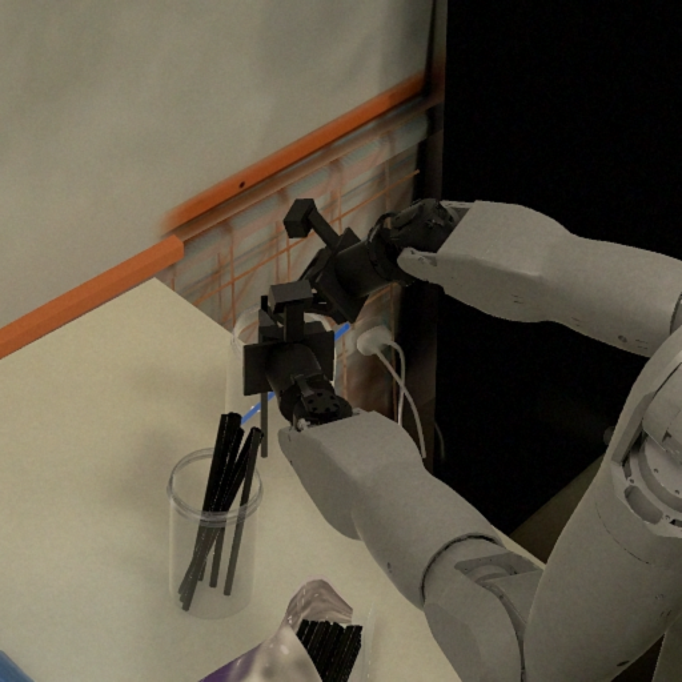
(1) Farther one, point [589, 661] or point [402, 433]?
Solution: point [402, 433]
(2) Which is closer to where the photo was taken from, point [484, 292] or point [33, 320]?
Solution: point [484, 292]
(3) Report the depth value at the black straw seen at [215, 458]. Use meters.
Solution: 2.26
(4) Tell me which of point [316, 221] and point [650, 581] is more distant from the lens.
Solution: point [316, 221]
